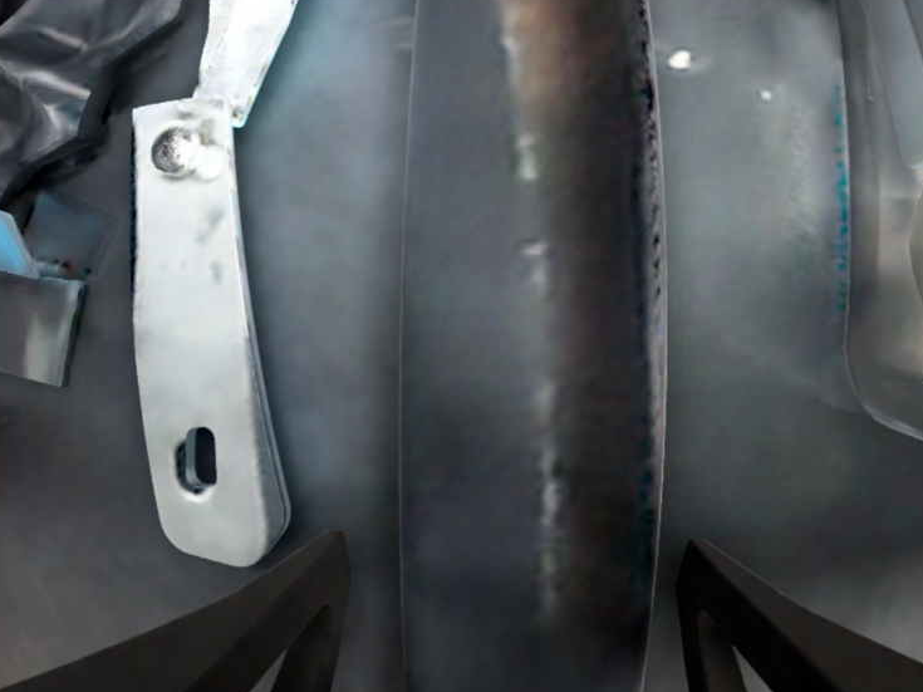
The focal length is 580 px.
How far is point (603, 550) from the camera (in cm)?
9.6
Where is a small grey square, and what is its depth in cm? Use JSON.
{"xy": [47, 315], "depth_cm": 11.7}
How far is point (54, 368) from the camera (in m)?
0.117
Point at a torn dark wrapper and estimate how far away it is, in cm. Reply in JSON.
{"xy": [79, 55], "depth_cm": 11.5}
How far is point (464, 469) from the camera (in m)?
0.098
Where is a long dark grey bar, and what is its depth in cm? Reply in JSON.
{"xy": [529, 652], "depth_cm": 9.6}
